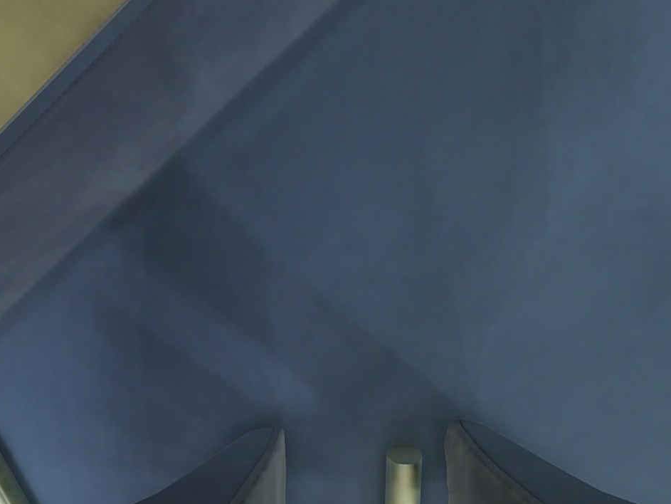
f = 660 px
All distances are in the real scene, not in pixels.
Question: How far are the spot at (574,320) and the spot at (280,0) from each other?
Answer: 0.061 meters.

Question: How far are the spot at (294,232) and the hex key @ (407,476) from each other?
Answer: 0.039 meters.

Question: How far are the spot at (505,406) and the spot at (502,214) from each other?
Answer: 0.030 meters.

Question: How far are the spot at (566,307) and the spot at (551,313) from each other?
Answer: 0.002 meters.

Question: What's the depth to the spot at (551,313)?
Answer: 0.095 meters.

Question: Compute the depth of the hex key @ (407,476) in camera coordinates.
Answer: 0.097 meters.

Question: What's the z-distance of the spot at (294,232) from the camera?
Answer: 0.092 meters.

Question: ok so the spot at (280,0) and the spot at (574,320), which one is further away from the camera in this shot
Answer: The spot at (574,320).

